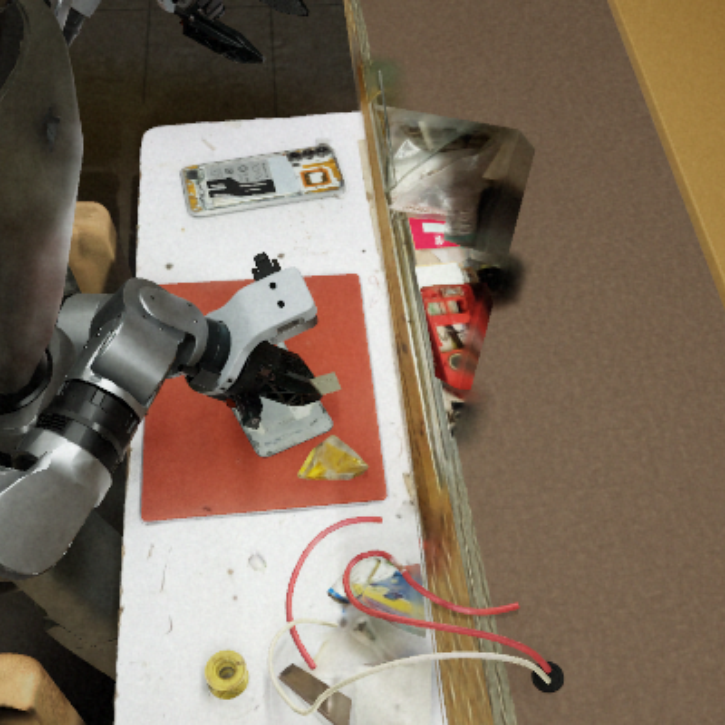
Operator: Tell me the actual length of the opened silver phone located at (222, 193). A rough figure will do.
Robot: 17 cm
Operator: What's the z-distance of the opened silver phone located at (222, 193) from the camera? A rough figure will do.
Robot: 113 cm
Operator: The yellow packet — depth? A rough figure will do.
Robot: 93 cm
